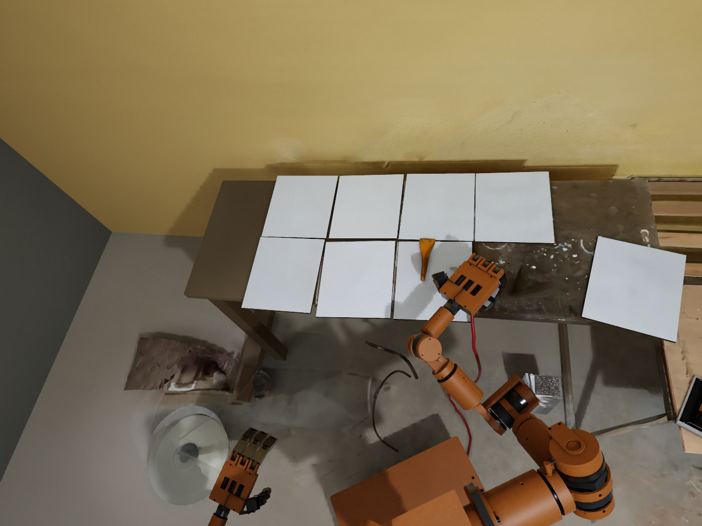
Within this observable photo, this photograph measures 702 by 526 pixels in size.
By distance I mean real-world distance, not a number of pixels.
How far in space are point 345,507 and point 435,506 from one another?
3.668 feet

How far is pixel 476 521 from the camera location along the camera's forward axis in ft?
3.035

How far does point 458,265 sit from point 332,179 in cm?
61.4

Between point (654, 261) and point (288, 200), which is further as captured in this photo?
point (288, 200)

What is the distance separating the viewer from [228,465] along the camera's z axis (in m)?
1.568

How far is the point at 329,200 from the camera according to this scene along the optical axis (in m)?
1.800

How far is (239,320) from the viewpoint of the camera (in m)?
2.026

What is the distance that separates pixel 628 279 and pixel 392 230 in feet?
2.507

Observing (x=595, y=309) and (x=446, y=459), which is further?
(x=446, y=459)

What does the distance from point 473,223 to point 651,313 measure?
59.8cm

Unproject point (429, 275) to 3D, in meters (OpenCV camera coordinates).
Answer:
(0.263, 0.043, 1.579)

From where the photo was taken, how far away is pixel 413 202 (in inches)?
68.03

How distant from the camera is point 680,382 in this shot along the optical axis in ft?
4.959

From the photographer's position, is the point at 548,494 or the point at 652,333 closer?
the point at 548,494

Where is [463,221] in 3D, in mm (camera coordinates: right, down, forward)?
(395, -146, 1653)

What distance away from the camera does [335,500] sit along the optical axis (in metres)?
1.899

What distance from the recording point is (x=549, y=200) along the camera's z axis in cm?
162.8
